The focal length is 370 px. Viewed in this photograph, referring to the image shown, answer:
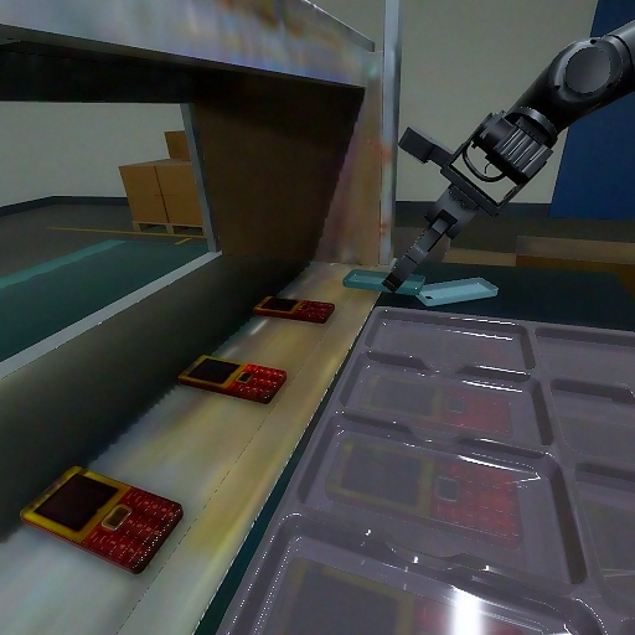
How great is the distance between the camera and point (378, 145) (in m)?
0.704

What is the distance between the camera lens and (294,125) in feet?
2.439

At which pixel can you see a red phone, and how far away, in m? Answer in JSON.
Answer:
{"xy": [134, 512], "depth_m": 0.311}

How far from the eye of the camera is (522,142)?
1.531 ft

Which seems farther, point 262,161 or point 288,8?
point 262,161

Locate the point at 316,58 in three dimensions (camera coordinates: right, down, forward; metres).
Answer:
(-0.001, -0.318, 0.457)

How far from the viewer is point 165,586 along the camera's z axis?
0.892 feet

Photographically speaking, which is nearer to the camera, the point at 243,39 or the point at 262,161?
the point at 243,39

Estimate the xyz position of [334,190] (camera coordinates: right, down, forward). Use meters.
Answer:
(0.035, -0.265, 0.774)

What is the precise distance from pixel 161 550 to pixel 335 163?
27.16 inches

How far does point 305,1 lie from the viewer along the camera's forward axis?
41.2 centimetres

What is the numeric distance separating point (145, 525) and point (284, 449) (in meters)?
0.135

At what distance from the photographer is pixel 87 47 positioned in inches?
8.41

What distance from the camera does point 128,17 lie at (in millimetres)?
214

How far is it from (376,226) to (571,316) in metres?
0.386

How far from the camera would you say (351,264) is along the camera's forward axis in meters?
0.836

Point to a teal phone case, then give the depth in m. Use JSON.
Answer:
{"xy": [378, 277], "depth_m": 0.694}

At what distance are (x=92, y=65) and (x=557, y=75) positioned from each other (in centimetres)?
65.1

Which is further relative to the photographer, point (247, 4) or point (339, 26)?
point (339, 26)
